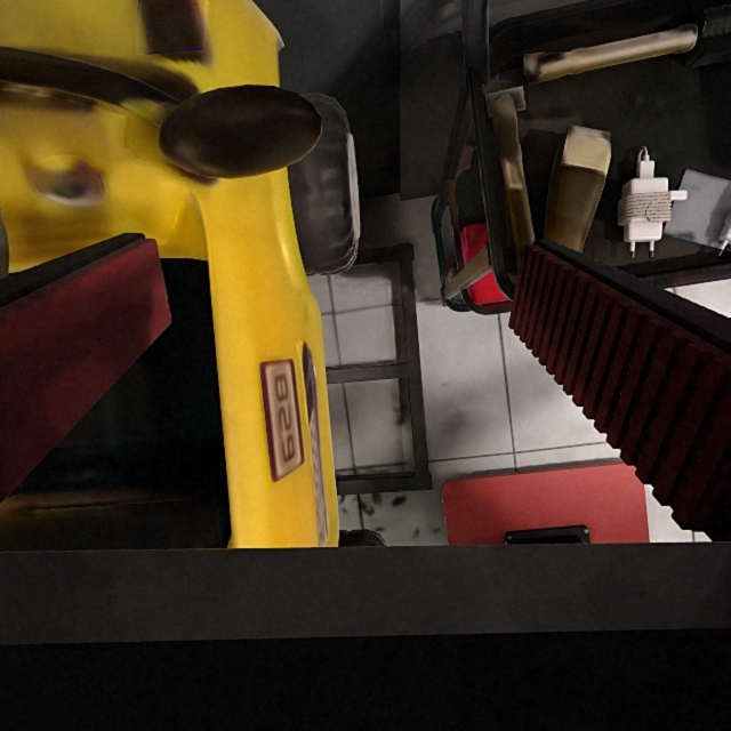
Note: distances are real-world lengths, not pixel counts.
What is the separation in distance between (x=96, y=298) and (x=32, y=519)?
0.403m

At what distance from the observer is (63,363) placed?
0.069 metres

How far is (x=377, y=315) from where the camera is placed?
1.102 meters

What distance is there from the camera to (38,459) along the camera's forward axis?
0.208ft

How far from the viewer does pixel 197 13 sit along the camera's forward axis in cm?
28.2

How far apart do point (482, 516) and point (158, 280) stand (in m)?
1.097

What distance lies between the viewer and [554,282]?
9.1 cm

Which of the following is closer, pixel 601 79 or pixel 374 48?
pixel 601 79

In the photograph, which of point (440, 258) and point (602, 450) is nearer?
point (440, 258)

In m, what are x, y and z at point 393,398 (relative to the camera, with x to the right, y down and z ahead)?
(0.071, 0.082, 1.115)

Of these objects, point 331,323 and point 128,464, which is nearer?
point 128,464

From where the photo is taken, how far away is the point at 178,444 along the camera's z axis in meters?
0.455

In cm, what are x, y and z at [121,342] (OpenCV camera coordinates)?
(-4.8, -0.5, 8.7)

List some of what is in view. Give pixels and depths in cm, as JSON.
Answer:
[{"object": "white charger", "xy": [640, 202], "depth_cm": 43.3}, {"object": "long beige stick", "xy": [591, 55], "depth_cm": 42.7}, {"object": "beige-brown stick", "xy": [504, 113], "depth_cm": 43.9}, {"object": "brown tapered handle", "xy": [588, 151], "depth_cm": 42.0}]

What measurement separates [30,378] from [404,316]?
3.307 feet

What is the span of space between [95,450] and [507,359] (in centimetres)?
89.0

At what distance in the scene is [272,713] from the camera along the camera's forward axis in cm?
1.8

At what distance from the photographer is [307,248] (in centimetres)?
39.4
